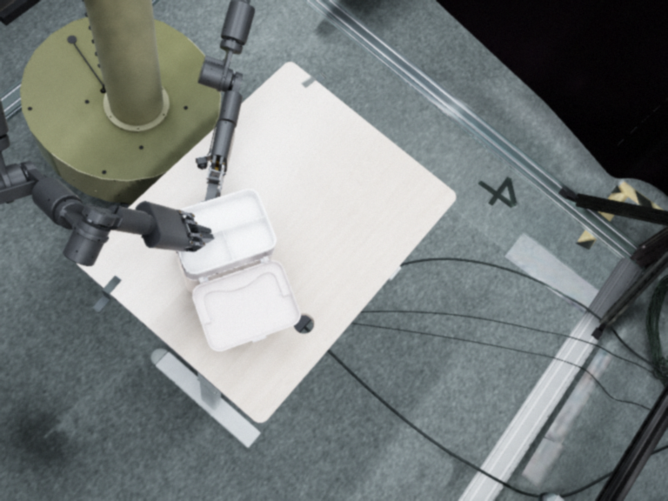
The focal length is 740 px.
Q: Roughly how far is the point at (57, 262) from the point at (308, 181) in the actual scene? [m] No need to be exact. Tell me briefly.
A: About 1.0m apart.
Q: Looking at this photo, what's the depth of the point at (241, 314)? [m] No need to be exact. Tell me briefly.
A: Its depth is about 1.7m.
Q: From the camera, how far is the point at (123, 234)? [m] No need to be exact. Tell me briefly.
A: Roughly 1.8m from the viewpoint.
